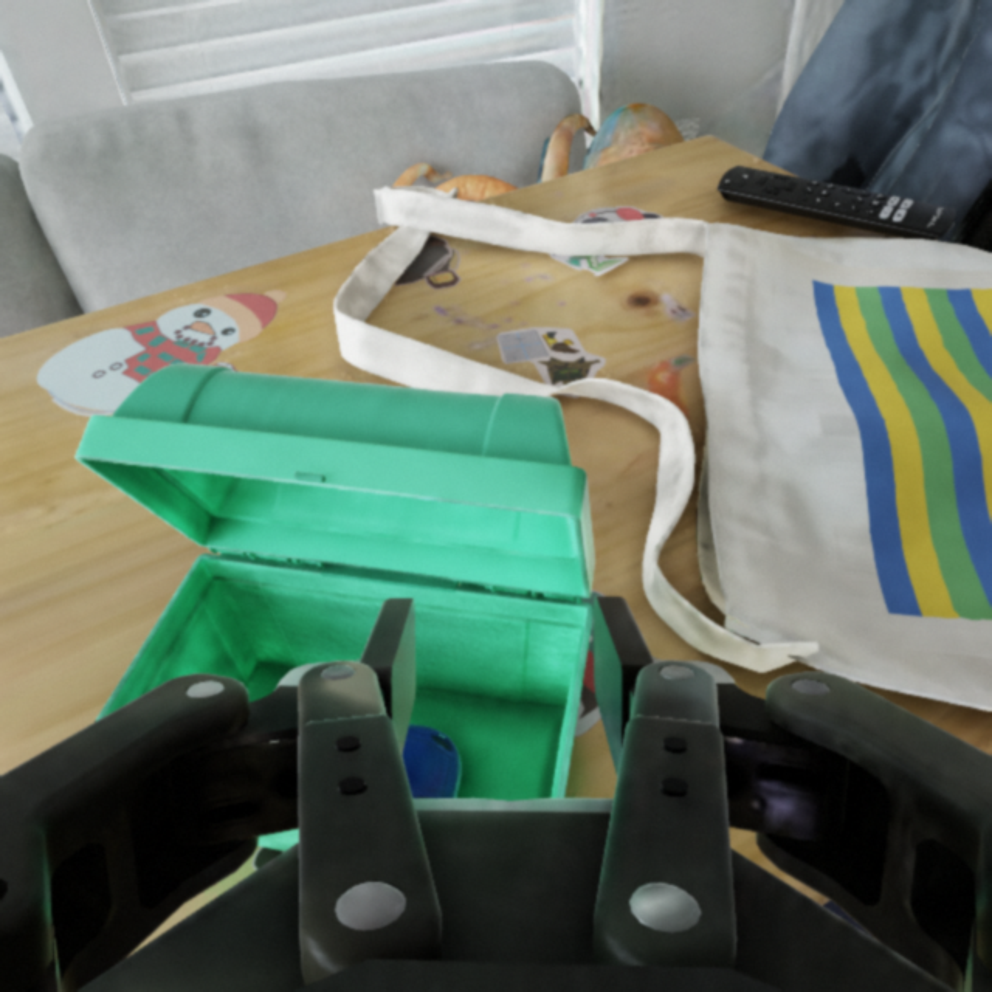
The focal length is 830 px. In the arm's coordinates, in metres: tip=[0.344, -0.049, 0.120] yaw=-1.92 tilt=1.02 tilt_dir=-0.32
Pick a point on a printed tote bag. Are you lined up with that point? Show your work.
Printed tote bag: pixel (888, 405)
Spot straight below the gripper: (523, 881)
Offset right in the image ≈ 0.185 m
Offset up in the image ≈ 0.219 m
Image right, in the arm's axes = (cos(yaw), sin(yaw)) = (cos(-1.92), sin(-1.92)) = (-0.342, -0.940)
Image up, in the arm's axes = (-sin(yaw), cos(yaw)) = (0.940, -0.342)
Move = offset right * image right + offset up * image up = 0.185 * (-0.342, -0.940) + 0.219 * (0.940, -0.342) = (0.143, -0.249) m
New position = tip + move = (0.344, -0.049) + (0.143, -0.249) = (0.487, -0.298) m
Distance to move = sqrt(0.143^2 + (-0.249)^2) = 0.287 m
Lined up (within 0.02 m)? 0.287 >= 0.02, so no
